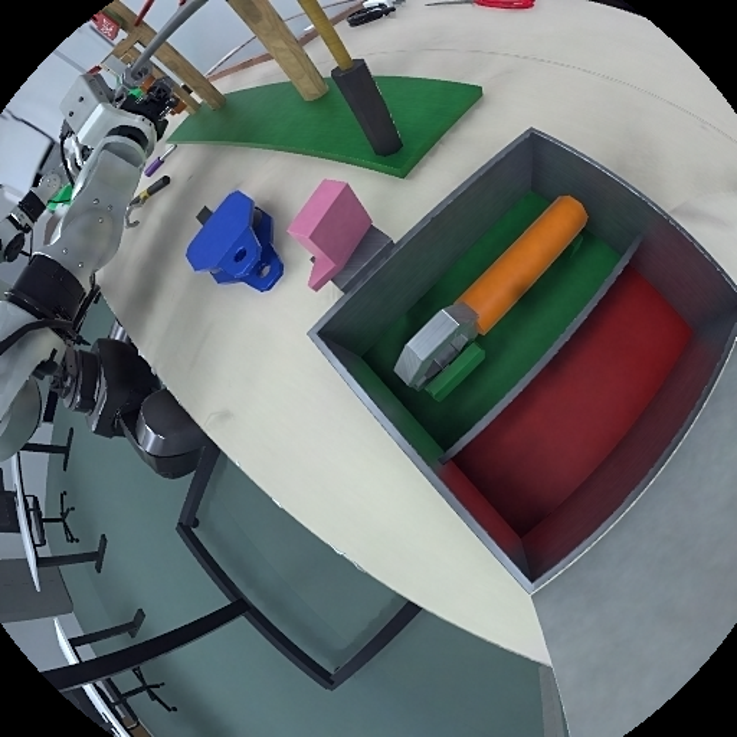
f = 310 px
**Question:** Which of the pulley @ (241, 222) and the black coiled cable @ (357, 20) is at the front, depth-wise?
**Answer:** the pulley

**Question:** From the camera's point of view, is the point at (590, 413) or the point at (148, 372) farther away?
**Answer:** The point at (148, 372) is farther.

**Question:** In three-dimensional space, how far apart are the pulley @ (241, 222) and the black coiled cable @ (357, 20)?
**Answer:** roughly 426 mm

**Question:** depth check: the point at (508, 218) beyond the point at (528, 465)?
**Answer:** yes

**Question:** What is the depth value of the point at (386, 141)?
**Answer:** About 143 mm.

**Question:** How far back from the lens is the point at (654, 285)?
**Answer:** About 91 mm from the camera.

**Question:** Say whether the point at (490, 370) is located less than 80 mm from the camera that shot this.
**Answer:** no

